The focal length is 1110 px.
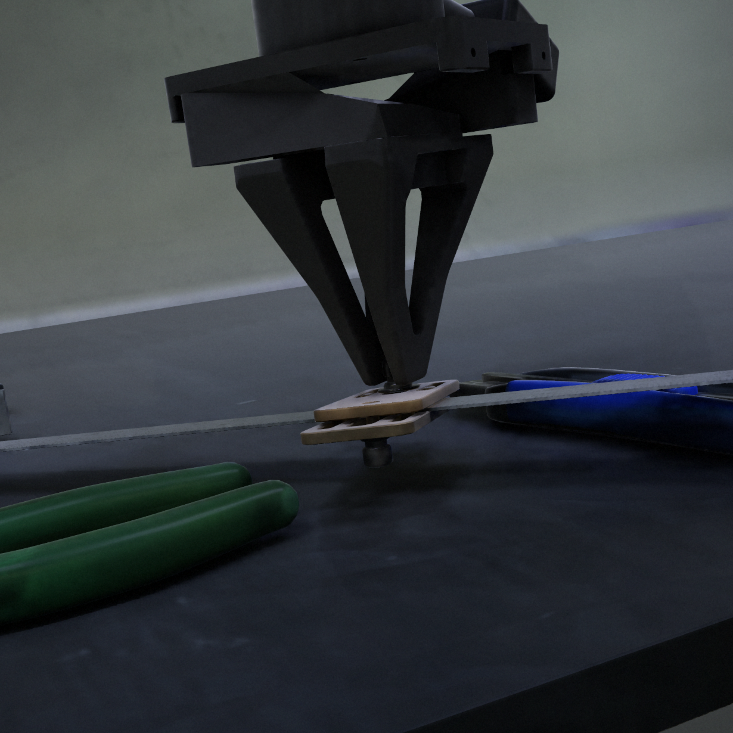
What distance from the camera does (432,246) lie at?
34.7 centimetres

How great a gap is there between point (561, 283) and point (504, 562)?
0.519 meters

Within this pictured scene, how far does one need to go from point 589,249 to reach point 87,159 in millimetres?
432

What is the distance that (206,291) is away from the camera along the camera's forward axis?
0.935 meters

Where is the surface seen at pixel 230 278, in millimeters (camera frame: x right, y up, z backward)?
(-116, 75, -942)

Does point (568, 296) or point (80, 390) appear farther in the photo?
point (568, 296)

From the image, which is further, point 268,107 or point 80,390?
point 80,390

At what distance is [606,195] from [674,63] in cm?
15.0

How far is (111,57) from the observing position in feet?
2.873

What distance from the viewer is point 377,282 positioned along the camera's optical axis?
322 millimetres

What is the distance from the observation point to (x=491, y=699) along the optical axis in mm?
191

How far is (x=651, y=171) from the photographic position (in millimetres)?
1109

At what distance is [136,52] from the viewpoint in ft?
2.898

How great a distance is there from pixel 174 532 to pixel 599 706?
0.109 m

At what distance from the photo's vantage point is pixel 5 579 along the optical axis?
243 mm

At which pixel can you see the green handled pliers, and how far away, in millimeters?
(43,579), 245 millimeters

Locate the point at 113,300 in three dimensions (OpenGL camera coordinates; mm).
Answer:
(-207, 54, -903)

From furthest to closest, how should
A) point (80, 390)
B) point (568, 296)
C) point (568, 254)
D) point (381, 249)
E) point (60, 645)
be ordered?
point (568, 254) > point (568, 296) > point (80, 390) > point (381, 249) > point (60, 645)
